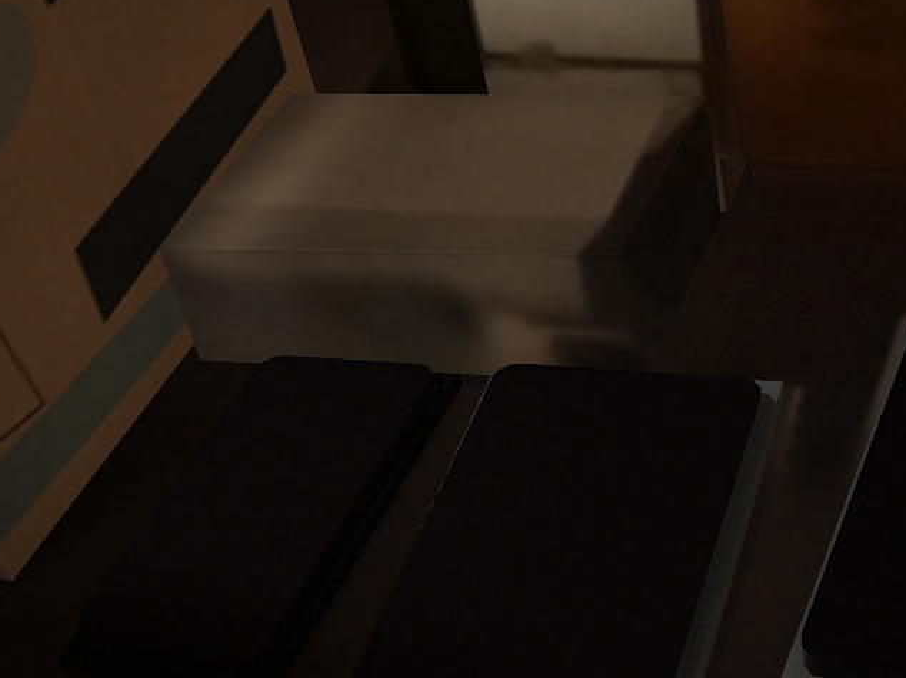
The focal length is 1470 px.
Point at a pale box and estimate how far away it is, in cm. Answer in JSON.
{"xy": [493, 199], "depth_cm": 52.3}
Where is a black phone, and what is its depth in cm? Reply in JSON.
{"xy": [205, 531], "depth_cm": 49.5}
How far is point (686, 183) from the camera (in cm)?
53.2
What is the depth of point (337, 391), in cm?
53.4
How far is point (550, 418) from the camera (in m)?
0.495
